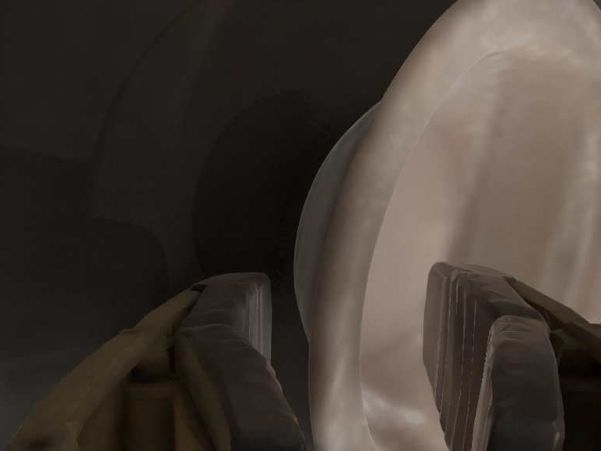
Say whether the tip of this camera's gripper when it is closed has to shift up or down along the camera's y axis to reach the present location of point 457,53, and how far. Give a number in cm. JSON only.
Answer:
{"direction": "up", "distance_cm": 5.3}

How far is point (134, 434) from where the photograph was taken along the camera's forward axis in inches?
4.40

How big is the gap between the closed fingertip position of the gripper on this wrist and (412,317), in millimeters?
86

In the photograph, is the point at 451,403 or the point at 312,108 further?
the point at 312,108

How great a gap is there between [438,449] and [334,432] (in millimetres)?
74

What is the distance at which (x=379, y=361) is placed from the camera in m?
0.231

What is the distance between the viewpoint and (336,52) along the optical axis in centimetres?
19.3

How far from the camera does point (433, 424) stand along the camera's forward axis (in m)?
0.222

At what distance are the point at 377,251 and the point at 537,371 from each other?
0.135m

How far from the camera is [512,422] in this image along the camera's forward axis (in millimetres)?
79

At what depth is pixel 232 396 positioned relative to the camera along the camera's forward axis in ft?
0.278

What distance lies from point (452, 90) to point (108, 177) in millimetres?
108

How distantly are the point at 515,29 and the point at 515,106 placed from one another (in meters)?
0.056

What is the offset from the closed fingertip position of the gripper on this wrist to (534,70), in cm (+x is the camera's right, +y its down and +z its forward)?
(5.4, -6.1, 4.1)

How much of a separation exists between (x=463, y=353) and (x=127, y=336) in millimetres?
60

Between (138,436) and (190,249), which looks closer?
(138,436)

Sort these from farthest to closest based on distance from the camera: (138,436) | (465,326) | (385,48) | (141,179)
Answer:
(385,48), (141,179), (465,326), (138,436)

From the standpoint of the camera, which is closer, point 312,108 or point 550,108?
point 312,108

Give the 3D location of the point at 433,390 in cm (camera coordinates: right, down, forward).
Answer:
(2.8, 3.5, 15.7)

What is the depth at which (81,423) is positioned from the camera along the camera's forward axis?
0.286 ft

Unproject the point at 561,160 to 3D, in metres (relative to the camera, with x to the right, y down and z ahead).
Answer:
(0.082, -0.020, 0.233)

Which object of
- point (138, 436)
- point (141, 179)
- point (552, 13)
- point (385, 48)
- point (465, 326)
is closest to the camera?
point (138, 436)

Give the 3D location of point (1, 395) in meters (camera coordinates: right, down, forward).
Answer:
(-0.059, 0.034, 0.145)

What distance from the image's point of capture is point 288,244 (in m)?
0.196

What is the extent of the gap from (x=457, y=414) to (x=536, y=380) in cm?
5.5

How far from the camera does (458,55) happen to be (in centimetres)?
15.3

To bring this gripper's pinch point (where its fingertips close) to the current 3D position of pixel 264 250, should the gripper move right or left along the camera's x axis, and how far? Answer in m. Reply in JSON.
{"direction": "left", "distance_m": 0.020}
